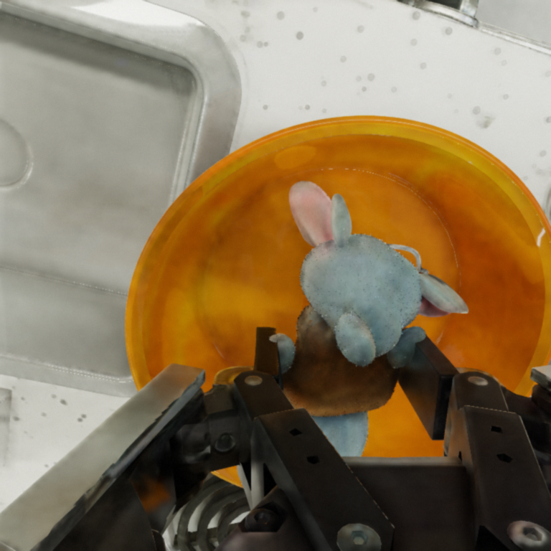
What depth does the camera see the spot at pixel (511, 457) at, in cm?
8.6 cm
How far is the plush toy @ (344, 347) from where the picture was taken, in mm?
126 mm
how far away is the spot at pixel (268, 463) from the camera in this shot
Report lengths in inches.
3.7 in
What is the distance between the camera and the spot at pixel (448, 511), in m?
0.081 m
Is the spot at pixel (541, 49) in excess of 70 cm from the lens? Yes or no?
No
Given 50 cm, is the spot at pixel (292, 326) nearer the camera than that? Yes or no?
Yes
